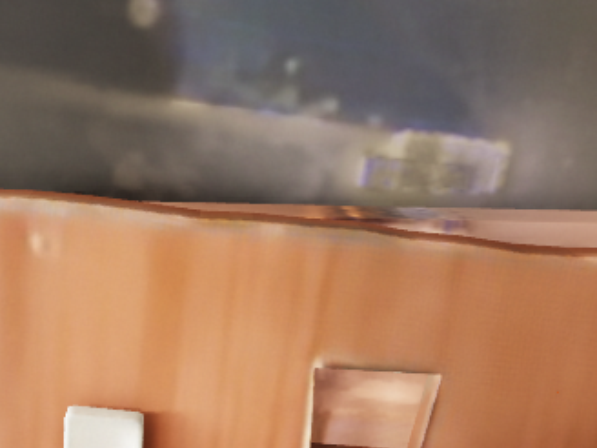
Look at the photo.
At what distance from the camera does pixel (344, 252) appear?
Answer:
About 21.2 cm.
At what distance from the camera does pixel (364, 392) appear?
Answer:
About 23.6 cm.
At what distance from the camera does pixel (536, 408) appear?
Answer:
About 23.4 cm.
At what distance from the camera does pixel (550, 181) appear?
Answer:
About 24.1 cm.
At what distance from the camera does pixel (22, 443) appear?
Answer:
About 21.6 cm.
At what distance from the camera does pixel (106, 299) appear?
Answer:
About 20.7 cm.
